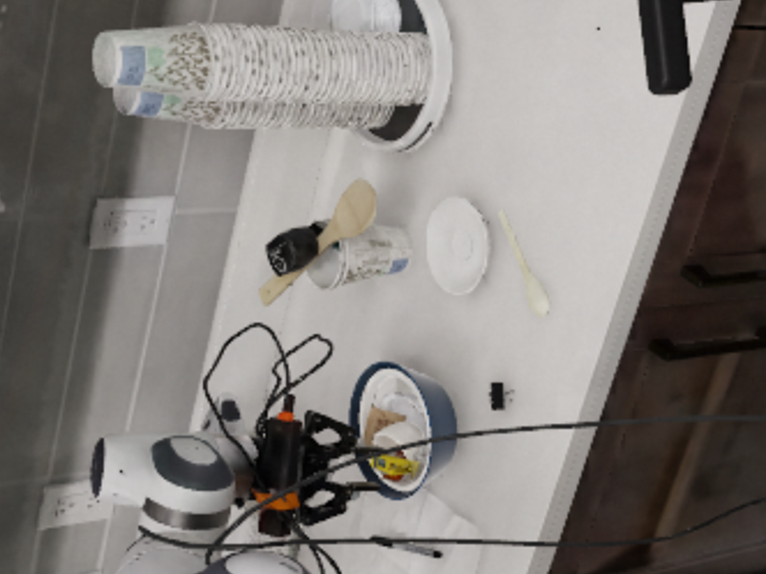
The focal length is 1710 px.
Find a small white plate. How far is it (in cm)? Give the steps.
Location: (448, 261)
Endpoints: (457, 196), (457, 294)
Size in pixels = 294 − 196 = 98 px
Actual size ≈ 12.1 cm
Depth = focal length × actual size / size in pixels = 1710 × 12.1 / 98 = 211.1 cm
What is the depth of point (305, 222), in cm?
237.8
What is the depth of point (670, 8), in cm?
133.4
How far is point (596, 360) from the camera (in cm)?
194.8
